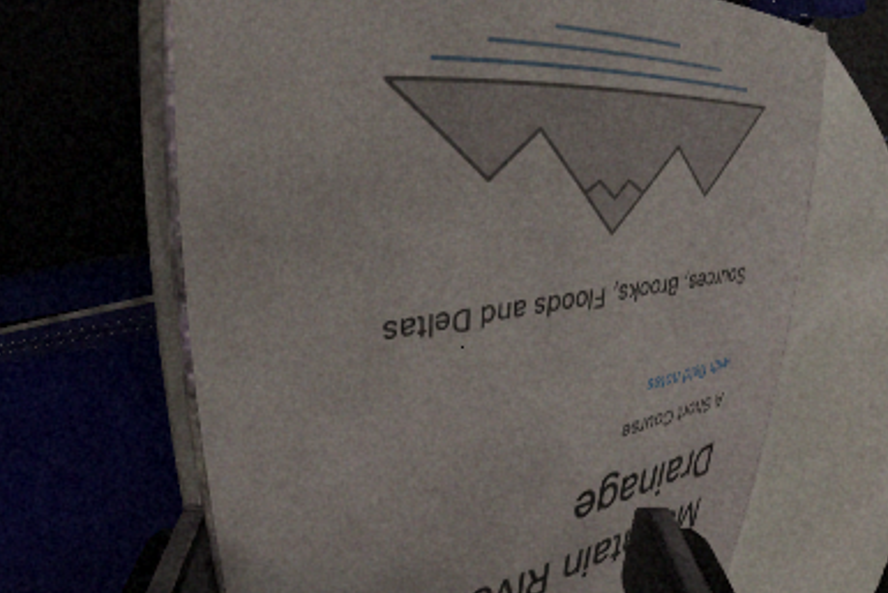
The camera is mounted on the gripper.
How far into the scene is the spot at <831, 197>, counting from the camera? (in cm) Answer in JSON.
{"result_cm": 32.7}
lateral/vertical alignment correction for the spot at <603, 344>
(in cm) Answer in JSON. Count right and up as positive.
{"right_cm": 4.2, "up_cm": 3.0}
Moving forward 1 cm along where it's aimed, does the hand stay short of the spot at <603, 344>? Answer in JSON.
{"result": true}
